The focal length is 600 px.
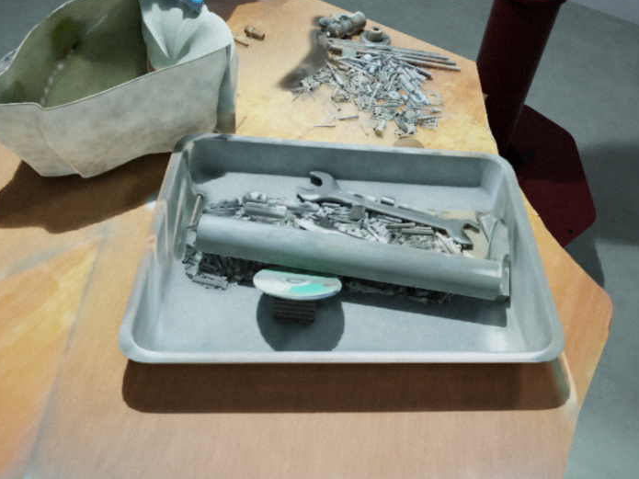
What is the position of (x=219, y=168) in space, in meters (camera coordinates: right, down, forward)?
(-0.121, -0.086, 0.727)

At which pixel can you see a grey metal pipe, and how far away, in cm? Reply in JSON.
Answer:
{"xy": [256, 248], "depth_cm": 60.7}

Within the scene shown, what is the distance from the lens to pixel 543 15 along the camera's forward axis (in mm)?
1111

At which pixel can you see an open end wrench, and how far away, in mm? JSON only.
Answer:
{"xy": [318, 194], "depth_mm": 700}

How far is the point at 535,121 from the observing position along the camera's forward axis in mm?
1604

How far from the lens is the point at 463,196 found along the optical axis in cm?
73.2

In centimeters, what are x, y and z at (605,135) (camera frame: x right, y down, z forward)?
(96.9, -35.1, 197.2)

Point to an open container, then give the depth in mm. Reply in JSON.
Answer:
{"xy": [71, 56], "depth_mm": 763}

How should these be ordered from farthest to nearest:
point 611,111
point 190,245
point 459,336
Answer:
point 611,111
point 190,245
point 459,336

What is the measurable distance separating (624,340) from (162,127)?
124.9 centimetres

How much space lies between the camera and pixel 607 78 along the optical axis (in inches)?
86.75

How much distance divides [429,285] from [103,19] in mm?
542

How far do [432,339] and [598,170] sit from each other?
1.505 meters

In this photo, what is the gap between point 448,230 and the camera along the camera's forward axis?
67.8 centimetres

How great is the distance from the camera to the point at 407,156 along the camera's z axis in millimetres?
718

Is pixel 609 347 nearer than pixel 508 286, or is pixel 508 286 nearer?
pixel 508 286

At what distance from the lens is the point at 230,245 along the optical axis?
1.995 ft

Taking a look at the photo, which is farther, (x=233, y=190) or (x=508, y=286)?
(x=233, y=190)

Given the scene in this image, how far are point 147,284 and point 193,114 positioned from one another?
0.227 m

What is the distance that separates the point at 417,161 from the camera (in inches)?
28.41
